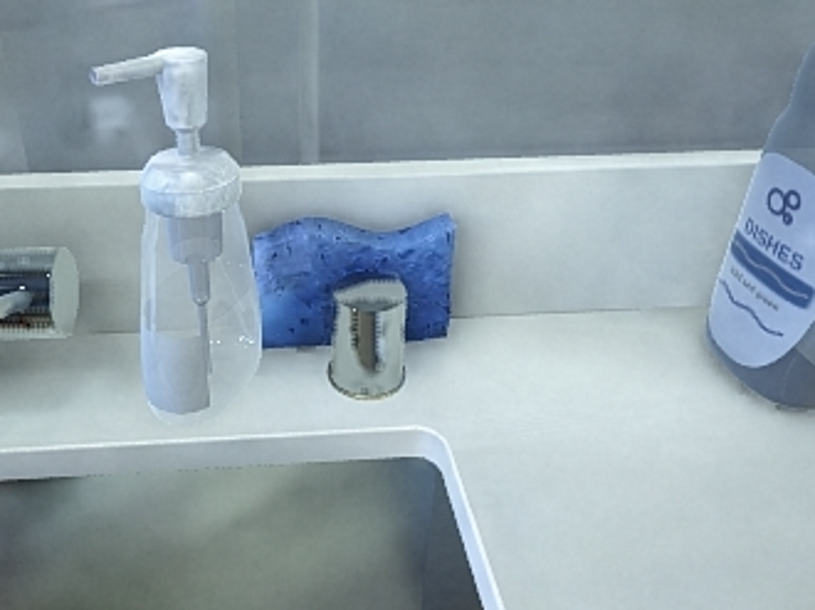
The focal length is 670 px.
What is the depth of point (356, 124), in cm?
38.3
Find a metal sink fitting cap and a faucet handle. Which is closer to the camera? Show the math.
Metal sink fitting cap: pixel (364, 374), depth ≈ 35.7 cm
Faucet handle: pixel (25, 290), depth ≈ 31.6 cm
Comparison: 31.6 < 35.7
Closer to the camera: faucet handle
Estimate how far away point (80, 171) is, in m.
0.384
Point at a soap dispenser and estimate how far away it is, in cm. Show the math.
Pixel: (193, 302)
Edge pixels: (152, 54), (215, 414)
Apparent size = √((215 − 152)² + (414 − 54)²) = 365 px
True size ≈ 18.0 cm
Depth = focal length × true size ÷ apparent size = 670 × 18.0 ÷ 365 = 33.0 cm
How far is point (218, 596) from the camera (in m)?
0.394
